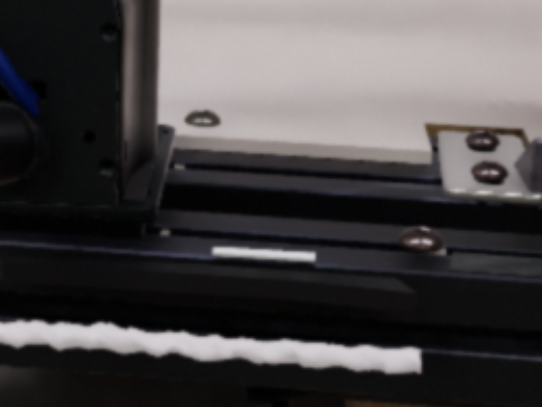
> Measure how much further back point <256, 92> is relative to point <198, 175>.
Estimated 9.6 centimeters.
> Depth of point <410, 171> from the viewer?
Around 49.9 centimeters.
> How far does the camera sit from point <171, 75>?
It's roughly 59.3 centimeters from the lens.
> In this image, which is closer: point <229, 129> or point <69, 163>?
That would be point <69, 163>.
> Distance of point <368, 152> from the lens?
It's about 50.6 centimeters away.
